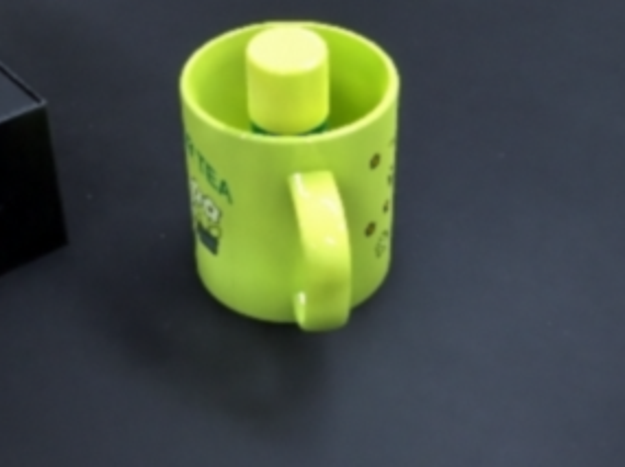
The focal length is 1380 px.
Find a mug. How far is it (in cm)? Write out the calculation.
Location: (334, 200)
Endpoints: (188, 176), (394, 176)
Apparent span = 394 − 188 = 206 px
Physical span ≈ 8.2 cm
Distance = focal length × physical span ÷ apparent span = 1380 × 8.2 ÷ 206 = 54.9 cm
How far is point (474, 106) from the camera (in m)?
0.700
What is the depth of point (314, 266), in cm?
50.3
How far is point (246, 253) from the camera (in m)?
0.548
